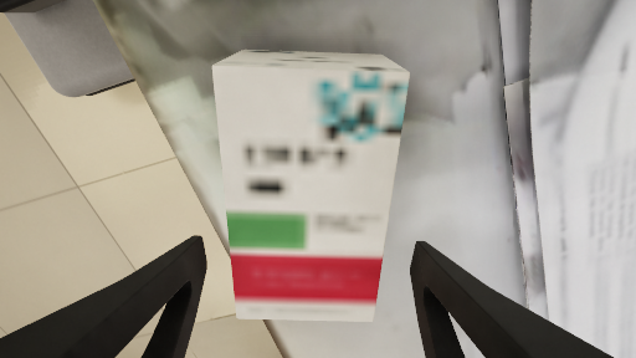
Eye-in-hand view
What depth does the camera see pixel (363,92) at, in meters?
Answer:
0.088 m
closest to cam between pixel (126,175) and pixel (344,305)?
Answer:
pixel (344,305)
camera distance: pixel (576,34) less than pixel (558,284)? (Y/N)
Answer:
Y
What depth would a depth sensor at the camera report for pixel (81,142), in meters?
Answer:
0.949 m
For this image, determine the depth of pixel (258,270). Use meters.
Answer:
0.113 m
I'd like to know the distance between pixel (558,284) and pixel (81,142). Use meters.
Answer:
1.116 m
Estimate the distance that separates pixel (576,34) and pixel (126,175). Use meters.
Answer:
1.097 m
